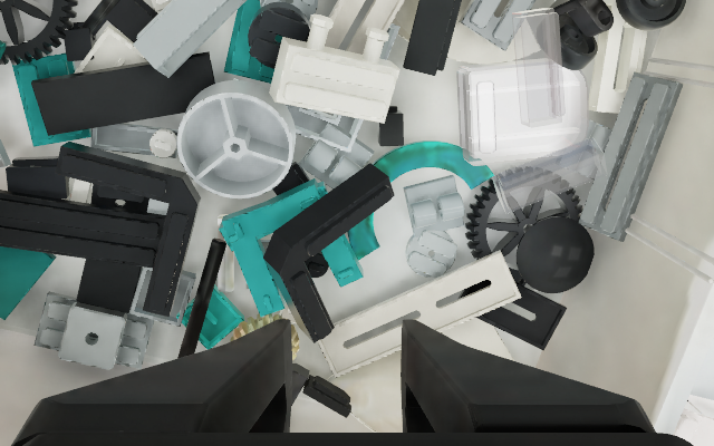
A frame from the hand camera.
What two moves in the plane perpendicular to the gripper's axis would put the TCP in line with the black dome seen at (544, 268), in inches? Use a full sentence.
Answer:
To line the gripper up with the black dome seen at (544, 268) in its own frame, it should move 2.4 in to the right and 1.0 in down.
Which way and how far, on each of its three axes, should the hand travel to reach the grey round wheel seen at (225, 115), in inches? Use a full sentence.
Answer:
Relative to the gripper's fingertips, the grey round wheel seen at (225, 115) is positioned 1.3 in to the left, 1.0 in up and 3.1 in forward.
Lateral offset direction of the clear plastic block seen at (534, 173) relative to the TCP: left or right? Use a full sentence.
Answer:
To reach the clear plastic block seen at (534, 173), the hand has to go right.
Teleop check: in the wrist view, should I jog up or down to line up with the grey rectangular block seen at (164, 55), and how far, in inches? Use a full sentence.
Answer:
From the hand camera's perspective, the grey rectangular block seen at (164, 55) is offset from the gripper centerline by 1.7 in up.
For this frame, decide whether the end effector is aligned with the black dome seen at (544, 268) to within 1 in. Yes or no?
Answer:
no
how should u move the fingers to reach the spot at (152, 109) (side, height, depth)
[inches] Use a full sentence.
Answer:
Seen from the gripper's frame, the fingertips reach the spot at (152, 109) by moving 2.2 in to the left, 1.0 in up and 3.5 in forward.
